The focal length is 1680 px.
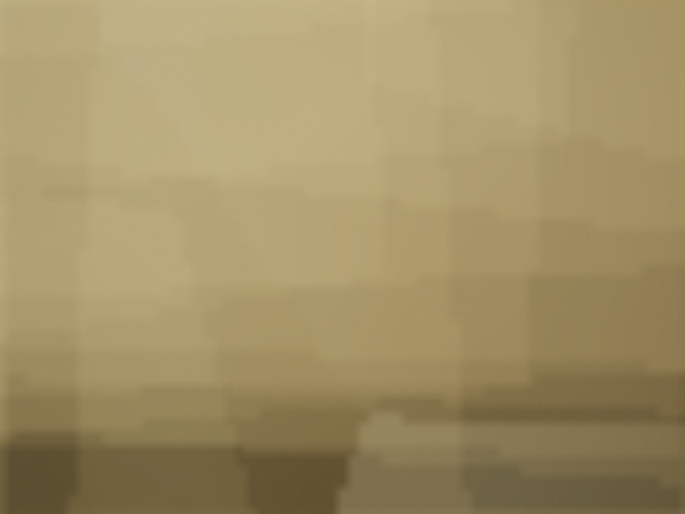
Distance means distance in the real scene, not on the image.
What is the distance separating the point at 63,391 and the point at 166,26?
41.0cm

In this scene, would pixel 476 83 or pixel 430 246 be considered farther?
pixel 430 246

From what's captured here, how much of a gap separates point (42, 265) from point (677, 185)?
54.7 centimetres

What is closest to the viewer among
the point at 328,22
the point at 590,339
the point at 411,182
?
the point at 328,22

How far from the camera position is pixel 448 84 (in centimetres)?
133.3

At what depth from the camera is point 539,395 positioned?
1.536 m

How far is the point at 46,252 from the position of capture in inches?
57.29

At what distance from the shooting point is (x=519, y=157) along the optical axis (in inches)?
54.05

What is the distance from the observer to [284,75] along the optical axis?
1.333m

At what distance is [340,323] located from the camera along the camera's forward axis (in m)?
1.492

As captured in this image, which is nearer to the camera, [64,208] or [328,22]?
[328,22]

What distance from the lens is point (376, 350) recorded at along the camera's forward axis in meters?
1.510

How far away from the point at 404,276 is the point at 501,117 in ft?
0.598

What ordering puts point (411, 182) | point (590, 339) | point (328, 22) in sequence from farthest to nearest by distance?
point (590, 339)
point (411, 182)
point (328, 22)

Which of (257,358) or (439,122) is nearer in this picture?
(439,122)

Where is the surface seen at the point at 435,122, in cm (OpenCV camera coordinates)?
(7.5, -10.8, 135.5)

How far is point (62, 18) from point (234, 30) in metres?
0.134

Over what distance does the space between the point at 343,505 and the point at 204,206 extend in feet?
1.236

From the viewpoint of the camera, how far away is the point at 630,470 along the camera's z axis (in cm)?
159.1

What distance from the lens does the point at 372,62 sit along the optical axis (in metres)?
1.322

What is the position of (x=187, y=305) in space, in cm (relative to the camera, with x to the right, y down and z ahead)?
(-13.6, 4.3, 148.6)

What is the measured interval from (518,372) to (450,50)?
345 millimetres

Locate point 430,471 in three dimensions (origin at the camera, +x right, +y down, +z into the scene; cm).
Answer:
(8.3, 20.4, 160.3)
